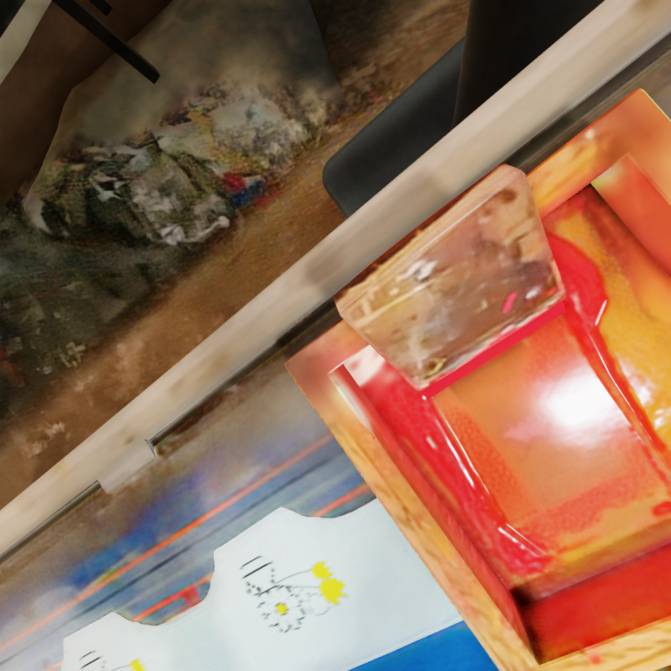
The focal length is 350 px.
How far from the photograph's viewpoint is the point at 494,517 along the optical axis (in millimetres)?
241

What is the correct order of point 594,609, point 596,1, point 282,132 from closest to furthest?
point 594,609
point 596,1
point 282,132

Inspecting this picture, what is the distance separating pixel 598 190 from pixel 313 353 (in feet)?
0.66

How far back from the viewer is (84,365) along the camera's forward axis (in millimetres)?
1512

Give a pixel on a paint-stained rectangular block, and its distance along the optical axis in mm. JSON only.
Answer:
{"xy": [499, 255], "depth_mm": 172}

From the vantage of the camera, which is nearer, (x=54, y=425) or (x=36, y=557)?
(x=36, y=557)

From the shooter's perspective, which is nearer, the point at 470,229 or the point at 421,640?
the point at 470,229

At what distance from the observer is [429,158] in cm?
23.7

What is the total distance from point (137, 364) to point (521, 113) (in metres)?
1.57

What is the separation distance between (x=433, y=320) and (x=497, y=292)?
0.04 meters

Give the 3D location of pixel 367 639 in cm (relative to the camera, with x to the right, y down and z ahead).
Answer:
(2.6, 24.3, 27.6)

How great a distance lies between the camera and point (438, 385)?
23.5 cm

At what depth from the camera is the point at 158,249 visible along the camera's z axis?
131.2cm

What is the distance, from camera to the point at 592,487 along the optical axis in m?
0.23

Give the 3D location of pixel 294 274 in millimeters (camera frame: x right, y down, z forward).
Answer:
(-32, -47, 268)

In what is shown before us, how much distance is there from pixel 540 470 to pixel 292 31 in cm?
141.4

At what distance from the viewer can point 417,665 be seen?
0.27 m

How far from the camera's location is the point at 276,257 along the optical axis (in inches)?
48.87
